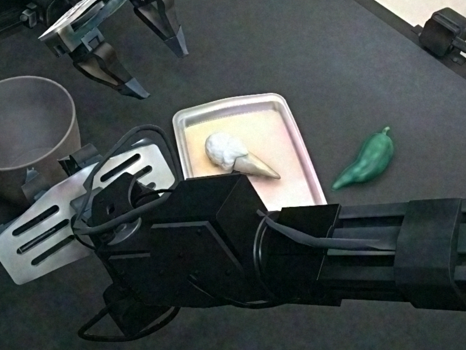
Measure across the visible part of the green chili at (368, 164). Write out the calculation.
Real size ≈ 3.2 cm
Opposite edges: (358, 156), (380, 174)
Apparent size = √((380 - 358)² + (174 - 156)²) = 28 px
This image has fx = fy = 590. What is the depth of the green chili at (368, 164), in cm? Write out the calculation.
Depth = focal length · real size / apparent size = 590 · 3.2 / 28 = 67.4 cm
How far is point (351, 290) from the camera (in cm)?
27.5
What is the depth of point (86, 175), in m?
0.46
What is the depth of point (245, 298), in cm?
31.0
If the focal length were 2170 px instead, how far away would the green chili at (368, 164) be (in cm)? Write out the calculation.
Depth = focal length · real size / apparent size = 2170 · 3.2 / 28 = 248.0 cm
